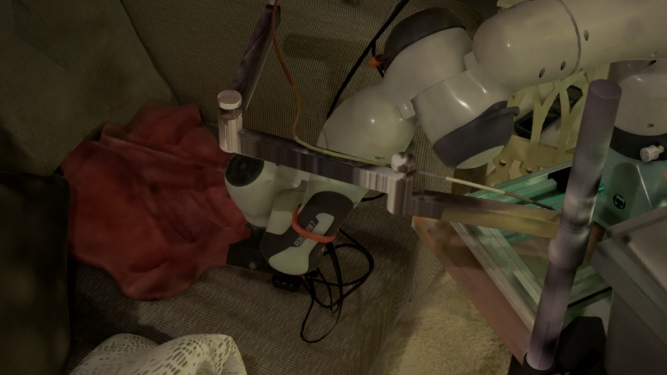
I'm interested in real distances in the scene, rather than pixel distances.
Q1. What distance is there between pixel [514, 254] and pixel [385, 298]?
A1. 49 cm

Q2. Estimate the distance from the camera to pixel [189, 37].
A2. 221 cm

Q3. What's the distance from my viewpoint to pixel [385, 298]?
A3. 198 cm

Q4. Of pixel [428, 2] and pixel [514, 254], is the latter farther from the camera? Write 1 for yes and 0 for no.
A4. 0

